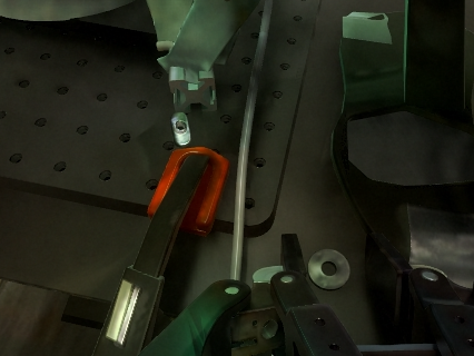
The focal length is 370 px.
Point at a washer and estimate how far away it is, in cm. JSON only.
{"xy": [323, 278], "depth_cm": 17.4}
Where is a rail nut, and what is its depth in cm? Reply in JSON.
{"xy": [181, 138], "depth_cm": 20.2}
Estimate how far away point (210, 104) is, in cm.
21.2
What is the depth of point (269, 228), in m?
0.19
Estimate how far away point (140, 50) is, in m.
0.24
